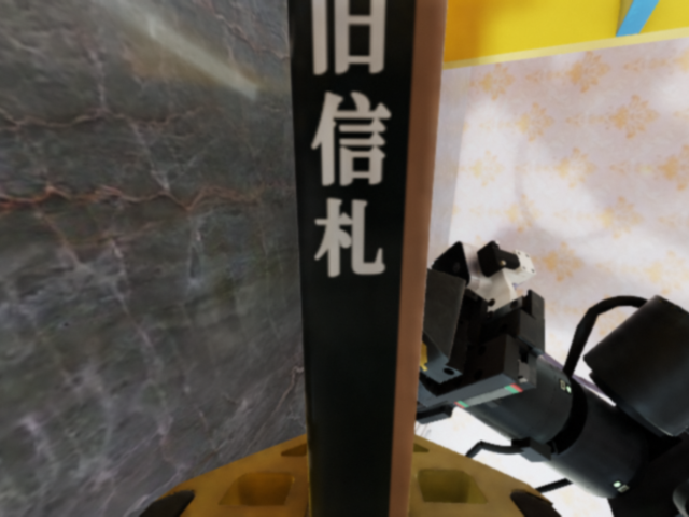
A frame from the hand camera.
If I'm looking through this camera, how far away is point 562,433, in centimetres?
19.3
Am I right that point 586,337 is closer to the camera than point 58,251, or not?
Nope
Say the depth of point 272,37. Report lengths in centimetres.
12.3
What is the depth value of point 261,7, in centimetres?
11.6
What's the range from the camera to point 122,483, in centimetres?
9.3
